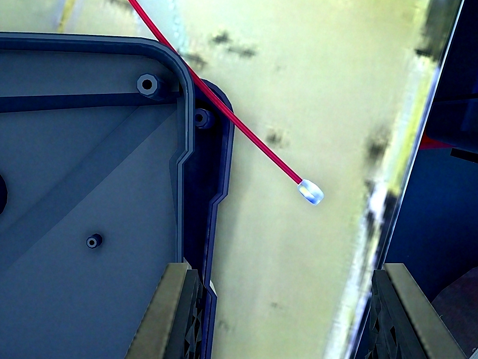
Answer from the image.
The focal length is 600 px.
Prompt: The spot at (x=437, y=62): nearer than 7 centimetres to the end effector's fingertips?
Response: no

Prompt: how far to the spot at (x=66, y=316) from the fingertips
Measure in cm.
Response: 12.0 centimetres

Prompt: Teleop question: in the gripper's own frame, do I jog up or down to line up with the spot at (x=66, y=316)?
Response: down

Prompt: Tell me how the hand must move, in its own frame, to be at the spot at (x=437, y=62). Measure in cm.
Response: right 7.0 centimetres; up 3.6 centimetres; forward 14.7 centimetres

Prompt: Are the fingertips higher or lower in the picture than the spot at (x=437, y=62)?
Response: lower

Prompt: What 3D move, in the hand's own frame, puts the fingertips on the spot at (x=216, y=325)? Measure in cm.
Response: left 2.3 centimetres; down 7.4 centimetres; forward 12.4 centimetres

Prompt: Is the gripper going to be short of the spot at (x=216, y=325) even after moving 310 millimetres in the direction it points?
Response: no

